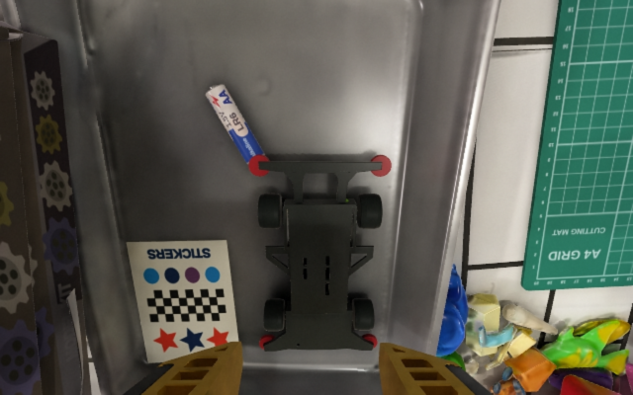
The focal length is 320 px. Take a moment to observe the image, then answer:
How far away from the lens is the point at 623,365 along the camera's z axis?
255 millimetres

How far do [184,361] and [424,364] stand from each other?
95mm

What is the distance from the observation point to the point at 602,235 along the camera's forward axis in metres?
0.229

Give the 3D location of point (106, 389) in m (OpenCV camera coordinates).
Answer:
(-0.145, 0.133, 0.220)

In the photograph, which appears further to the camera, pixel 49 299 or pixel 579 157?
pixel 579 157

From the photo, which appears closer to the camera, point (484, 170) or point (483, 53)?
point (483, 53)

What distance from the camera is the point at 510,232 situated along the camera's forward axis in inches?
9.10

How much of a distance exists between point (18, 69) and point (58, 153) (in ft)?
0.135

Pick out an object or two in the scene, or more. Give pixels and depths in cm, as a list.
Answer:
- black toy car chassis (316, 314): 22.4 cm
- cream toy block (483, 322): 23.5 cm
- sticker sheet (188, 307): 23.7 cm
- beige toy peg (527, 321): 23.7 cm
- pale yellow toy (516, 345): 24.5 cm

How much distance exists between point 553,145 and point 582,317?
0.479 feet

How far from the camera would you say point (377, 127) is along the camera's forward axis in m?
0.206

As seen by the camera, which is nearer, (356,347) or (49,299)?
(49,299)

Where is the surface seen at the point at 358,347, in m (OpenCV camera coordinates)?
(0.031, 0.110, 0.233)

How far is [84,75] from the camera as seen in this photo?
19.0cm

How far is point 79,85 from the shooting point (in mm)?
187

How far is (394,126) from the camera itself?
20.6 cm

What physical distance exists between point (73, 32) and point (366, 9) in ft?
0.555

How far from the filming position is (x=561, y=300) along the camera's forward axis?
9.74 inches
